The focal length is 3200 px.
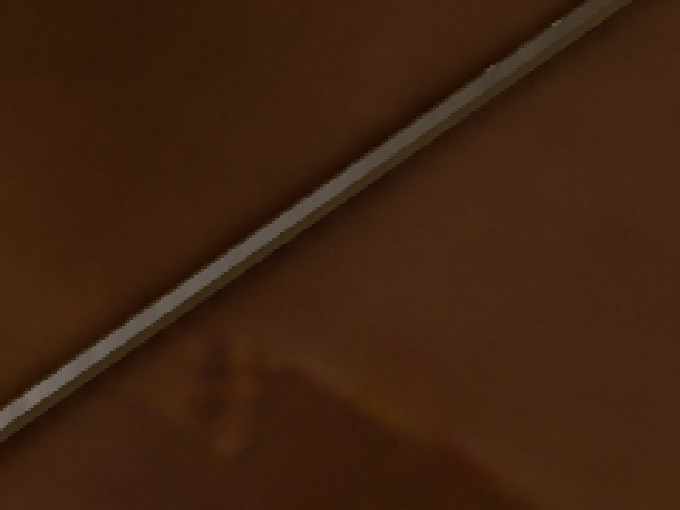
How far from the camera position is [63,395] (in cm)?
107.5

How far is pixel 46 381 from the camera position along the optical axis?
107.3cm

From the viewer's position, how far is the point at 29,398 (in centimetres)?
106.9

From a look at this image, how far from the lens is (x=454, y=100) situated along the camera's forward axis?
3.743 feet

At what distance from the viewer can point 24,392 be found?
1.073m

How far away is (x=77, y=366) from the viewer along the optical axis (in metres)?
1.077

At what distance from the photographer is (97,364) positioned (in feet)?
3.540

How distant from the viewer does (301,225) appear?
1114mm
